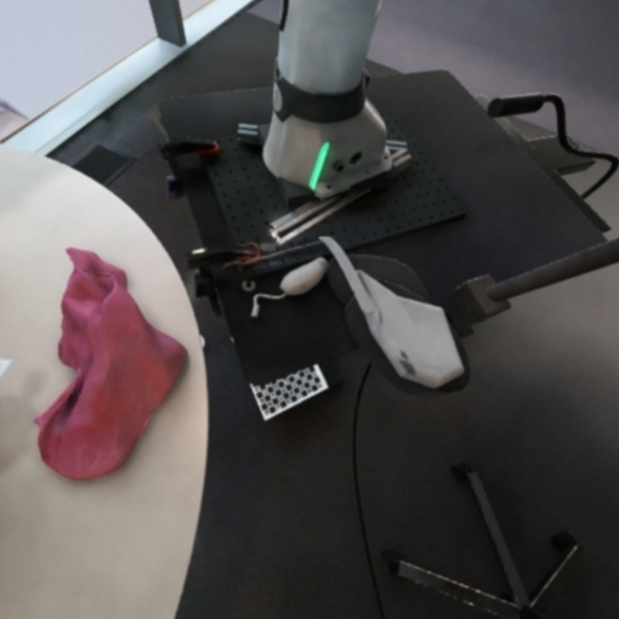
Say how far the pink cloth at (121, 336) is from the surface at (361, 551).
Estimated: 41.9 in.
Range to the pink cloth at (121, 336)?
About 12.3 in from the camera.
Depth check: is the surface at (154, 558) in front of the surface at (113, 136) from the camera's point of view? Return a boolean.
true
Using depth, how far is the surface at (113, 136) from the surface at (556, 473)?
The distance is about 96.9 in.
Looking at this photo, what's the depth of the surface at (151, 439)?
That's 13.8 in.
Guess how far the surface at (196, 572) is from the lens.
Somewhere near 36.6 in.
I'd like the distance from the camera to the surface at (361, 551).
40.1 in.
